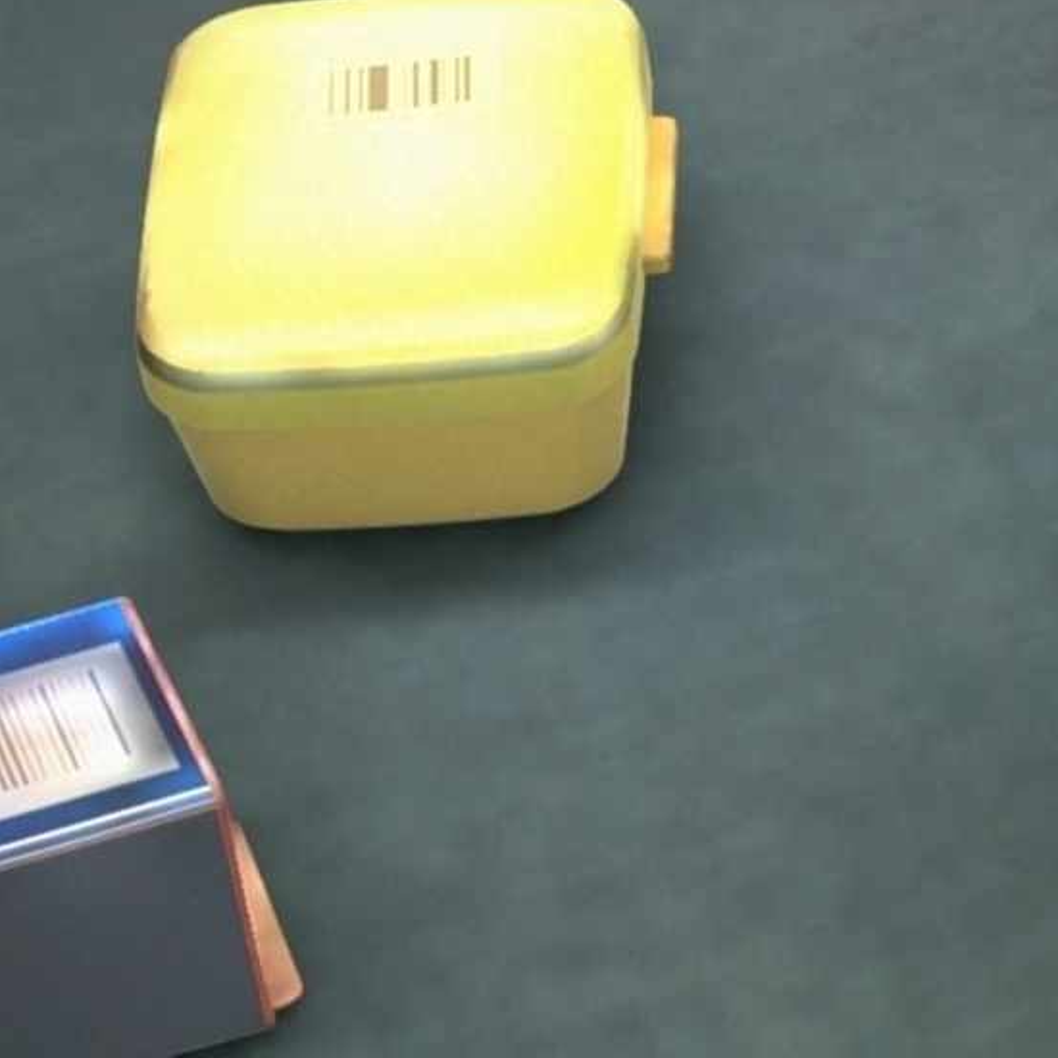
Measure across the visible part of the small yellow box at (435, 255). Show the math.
Actual size ≈ 8.2 cm
Edges: (140, 270), (673, 244)
Size in pixels = √((673 − 140)² + (270 − 244)²) = 534 px
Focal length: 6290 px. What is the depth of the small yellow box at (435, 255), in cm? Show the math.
Distance from the camera = focal length × actual size / size in pixels = 6290 × 8.2 / 534 = 96.6 cm
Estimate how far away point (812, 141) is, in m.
1.04
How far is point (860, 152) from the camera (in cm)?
104.1
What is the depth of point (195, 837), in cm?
88.6
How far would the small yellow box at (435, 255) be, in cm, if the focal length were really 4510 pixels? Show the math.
Distance from the camera = focal length × actual size / size in pixels = 4510 × 8.2 / 534 = 69.3 cm
